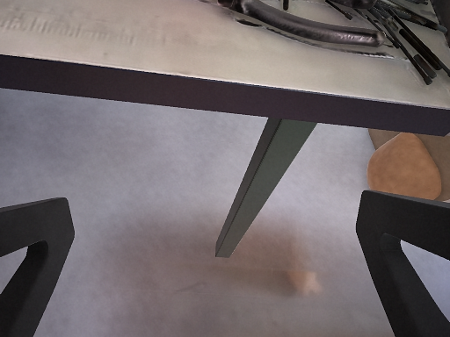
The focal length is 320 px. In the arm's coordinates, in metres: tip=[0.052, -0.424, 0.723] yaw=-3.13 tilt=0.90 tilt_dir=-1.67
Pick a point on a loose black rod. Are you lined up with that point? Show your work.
Loose black rod: pixel (428, 49)
Where the gripper would land if lowered vertically: (180, 323)
Gap right in the picture ≈ 0.150 m
Gap up in the picture ≈ 0.141 m
Picture right, in the arm's axes = (cos(yaw), sin(yaw)) = (cos(-3.13), sin(-3.13)) = (-1.000, -0.012)
Picture up, in the arm's axes = (-sin(yaw), cos(yaw)) = (0.012, -1.000)
Move = gap right × picture right + gap up × picture up = 0.150 × (-1.000, -0.012) + 0.141 × (0.012, -1.000) = (-0.148, -0.143) m
New position = tip + move = (0.052, -0.424) + (-0.148, -0.143) = (-0.096, -0.567) m
Distance to move = √((-0.148)² + (-0.143)²) = 0.206 m
Lined up (within 0.02 m)? 0.206 ≥ 0.02, so no
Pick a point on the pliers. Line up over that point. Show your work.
Pliers: pixel (350, 35)
Where the gripper would land if lowered vertically: (180, 323)
Gap right in the picture ≈ 0.092 m
Gap up in the picture ≈ 0.142 m
Picture right, in the arm's axes = (cos(yaw), sin(yaw)) = (cos(-3.13), sin(-3.13)) = (-1.000, -0.012)
Picture up, in the arm's axes = (-sin(yaw), cos(yaw)) = (0.012, -1.000)
Move = gap right × picture right + gap up × picture up = 0.092 × (-1.000, -0.012) + 0.142 × (0.012, -1.000) = (-0.090, -0.143) m
New position = tip + move = (0.052, -0.424) + (-0.090, -0.143) = (-0.038, -0.567) m
Distance to move = √((-0.090)² + (-0.143)²) = 0.169 m
Lined up already (within 0.02 m)? 0.169 ≥ 0.02, so no
